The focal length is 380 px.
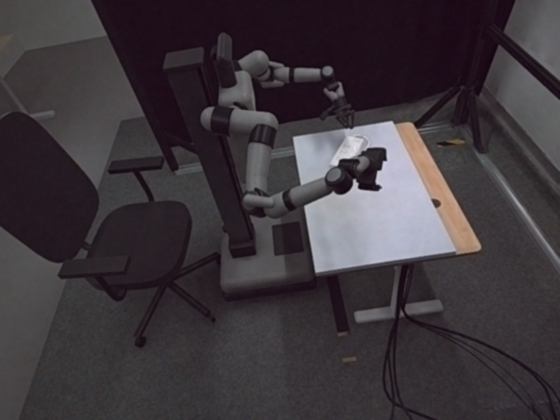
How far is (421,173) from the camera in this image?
1.647 m

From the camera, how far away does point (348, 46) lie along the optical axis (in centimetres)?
262.9

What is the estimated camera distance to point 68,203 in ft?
5.433

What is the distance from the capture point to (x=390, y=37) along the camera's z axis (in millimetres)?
2580

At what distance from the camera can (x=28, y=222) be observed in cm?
144.6

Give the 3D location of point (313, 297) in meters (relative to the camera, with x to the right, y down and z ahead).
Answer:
(0.172, 0.452, 1.989)

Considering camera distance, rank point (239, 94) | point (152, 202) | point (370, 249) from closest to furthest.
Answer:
point (239, 94) → point (370, 249) → point (152, 202)

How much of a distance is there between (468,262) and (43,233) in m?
1.979

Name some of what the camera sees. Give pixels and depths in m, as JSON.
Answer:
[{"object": "office chair", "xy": [30, 192], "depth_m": 1.477}]

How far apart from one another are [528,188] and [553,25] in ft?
2.932

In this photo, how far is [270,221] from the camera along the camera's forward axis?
2.101 meters

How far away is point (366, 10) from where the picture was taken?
8.044 feet

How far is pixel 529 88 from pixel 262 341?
2202 millimetres

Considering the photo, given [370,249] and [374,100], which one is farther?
[374,100]

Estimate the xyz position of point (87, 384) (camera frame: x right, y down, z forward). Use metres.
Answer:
(-0.926, 0.841, 1.846)

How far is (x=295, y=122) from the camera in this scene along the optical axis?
9.998 feet

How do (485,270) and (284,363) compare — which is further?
(485,270)

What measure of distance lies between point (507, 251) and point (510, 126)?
109.0 cm
